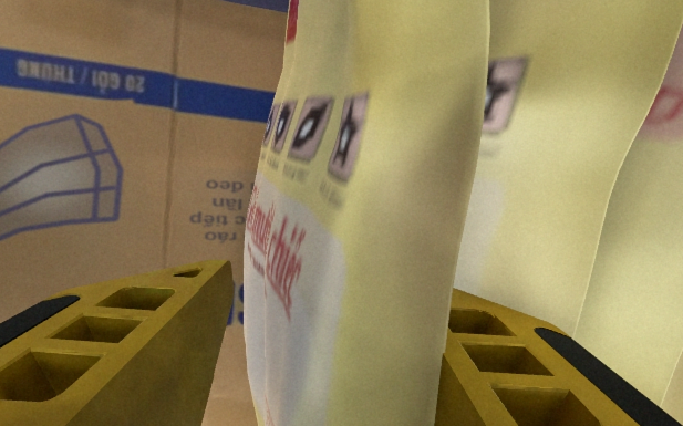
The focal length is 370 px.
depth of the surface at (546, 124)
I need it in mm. approximately 79 mm
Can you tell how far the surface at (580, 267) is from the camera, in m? approximately 0.075 m
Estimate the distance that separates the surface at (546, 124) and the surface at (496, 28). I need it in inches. approximately 1.1 in
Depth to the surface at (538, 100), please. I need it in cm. approximately 8.1 cm
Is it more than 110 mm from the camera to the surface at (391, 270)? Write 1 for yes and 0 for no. 0
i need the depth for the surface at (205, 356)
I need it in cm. approximately 8.2 cm
